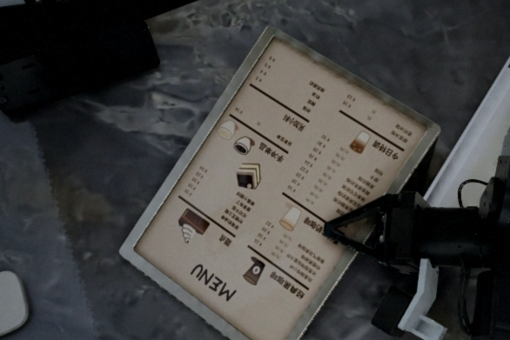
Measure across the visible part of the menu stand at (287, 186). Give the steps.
Physical size: about 30.2 cm
Opposite edges: (200, 318), (360, 78)
Size in pixels = sqrt((360 - 200)^2 + (318 - 78)^2) = 288 px
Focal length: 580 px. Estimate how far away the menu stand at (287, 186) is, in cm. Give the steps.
Distance from the camera = focal length * physical size / size in pixels = 580 * 30.2 / 288 = 60.8 cm
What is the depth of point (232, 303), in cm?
61.0
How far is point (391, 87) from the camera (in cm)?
70.8
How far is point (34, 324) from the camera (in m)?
0.621
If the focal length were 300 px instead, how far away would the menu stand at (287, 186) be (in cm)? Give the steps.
Distance from the camera = focal length * physical size / size in pixels = 300 * 30.2 / 288 = 31.5 cm
